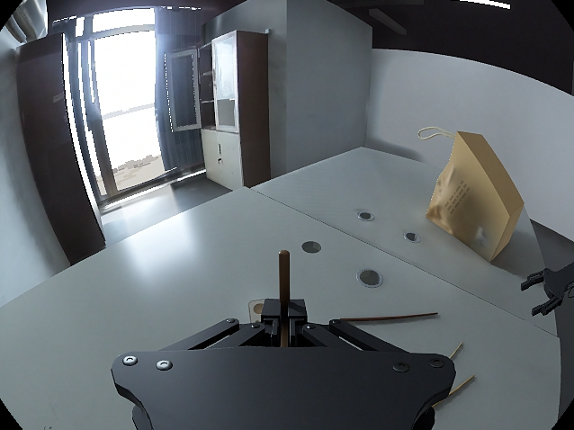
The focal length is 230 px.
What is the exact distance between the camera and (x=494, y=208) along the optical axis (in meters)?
0.54

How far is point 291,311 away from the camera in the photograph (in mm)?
93

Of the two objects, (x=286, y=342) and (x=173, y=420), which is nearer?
(x=173, y=420)

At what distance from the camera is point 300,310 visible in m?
0.09

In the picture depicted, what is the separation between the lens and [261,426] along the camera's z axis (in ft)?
0.10

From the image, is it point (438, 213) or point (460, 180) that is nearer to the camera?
point (460, 180)

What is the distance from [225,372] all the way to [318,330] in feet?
0.13

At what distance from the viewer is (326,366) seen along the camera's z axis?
5.0 centimetres

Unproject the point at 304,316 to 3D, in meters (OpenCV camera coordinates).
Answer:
(0.007, 0.041, 0.089)

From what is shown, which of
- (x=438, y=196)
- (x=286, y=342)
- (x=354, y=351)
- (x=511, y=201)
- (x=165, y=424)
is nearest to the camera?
(x=165, y=424)

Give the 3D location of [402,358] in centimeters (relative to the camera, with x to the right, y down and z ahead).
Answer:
(3.1, 3.8, 4.9)

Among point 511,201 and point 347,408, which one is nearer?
point 347,408

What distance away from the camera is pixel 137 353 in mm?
48

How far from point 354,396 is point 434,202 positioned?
0.94 metres

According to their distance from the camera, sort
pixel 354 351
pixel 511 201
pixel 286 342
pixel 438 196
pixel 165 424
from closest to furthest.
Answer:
pixel 165 424 < pixel 354 351 < pixel 286 342 < pixel 511 201 < pixel 438 196

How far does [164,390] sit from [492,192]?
0.85 meters

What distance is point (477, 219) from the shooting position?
2.013ft

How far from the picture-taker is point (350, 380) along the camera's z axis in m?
0.04

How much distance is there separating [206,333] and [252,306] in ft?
0.86

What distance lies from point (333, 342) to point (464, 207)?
849 millimetres

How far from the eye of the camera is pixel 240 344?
66mm

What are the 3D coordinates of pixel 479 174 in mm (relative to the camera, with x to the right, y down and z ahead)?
(624, -133, 576)

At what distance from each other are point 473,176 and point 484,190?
0.195ft
